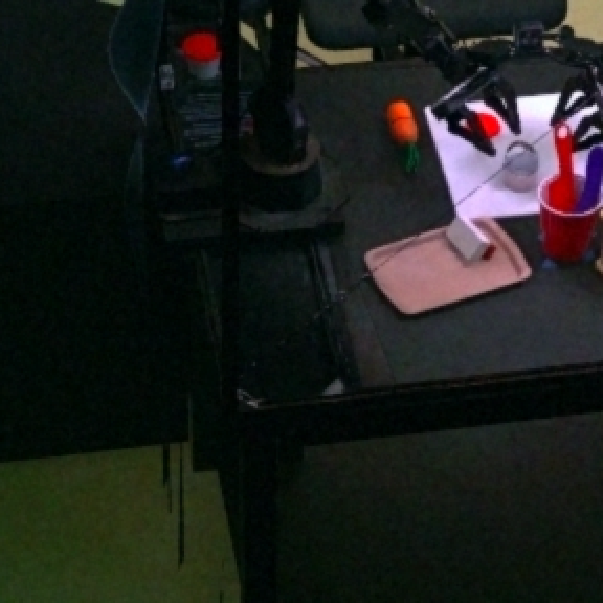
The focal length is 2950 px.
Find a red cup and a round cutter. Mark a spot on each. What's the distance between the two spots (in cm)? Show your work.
Red cup: at (572, 229), depth ≈ 440.6 cm
Round cutter: at (520, 164), depth ≈ 460.2 cm
Offset in the image plane ≈ 13.1 cm
Depth offset = 460.2 - 440.6 = 19.6 cm
Straight-line distance = √(offset in the image plane² + depth offset²) = √(13.1² + 19.6²) = 23.6 cm
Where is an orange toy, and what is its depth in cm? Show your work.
Location: (405, 132)
Edge pixels: (403, 119), (407, 169)
Size in pixels = √((407 - 403)² + (169 - 119)²) = 50 px
Actual size ≈ 8.2 cm
Distance = focal length · actual size / size in pixels = 2950 · 8.2 / 50 = 483.8 cm
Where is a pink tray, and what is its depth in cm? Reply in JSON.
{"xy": [447, 279], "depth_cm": 441.9}
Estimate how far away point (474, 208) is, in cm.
453.7
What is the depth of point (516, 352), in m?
4.319
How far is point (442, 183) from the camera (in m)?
4.583
